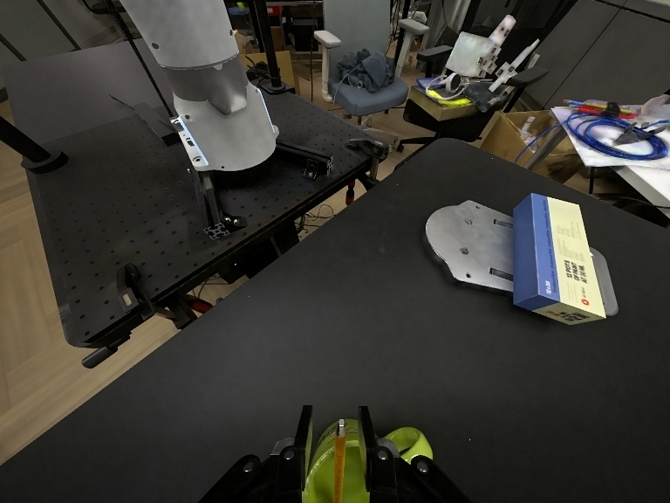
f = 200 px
required TCP move to reach the silver metal plate at pixel x=468, y=243	0.232 m right, 0.157 m up and 0.187 m forward
the surface at x=5, y=499 offset left or right of the jaws	0.349 m left
the surface at x=584, y=288 lateral displacement from the jaws	0.324 m right
fingertip-to-surface at x=434, y=381 distance	0.181 m
